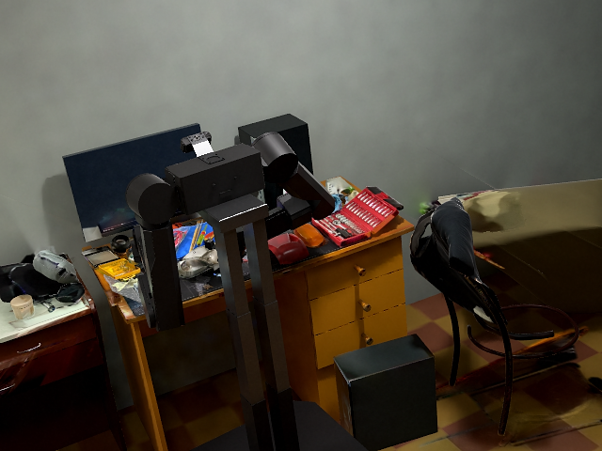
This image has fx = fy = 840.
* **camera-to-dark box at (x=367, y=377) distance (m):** 3.06
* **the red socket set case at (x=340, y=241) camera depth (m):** 3.04
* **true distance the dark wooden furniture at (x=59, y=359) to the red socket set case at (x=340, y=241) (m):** 1.06
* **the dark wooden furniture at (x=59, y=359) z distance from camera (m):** 2.85
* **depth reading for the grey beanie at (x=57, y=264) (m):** 2.81
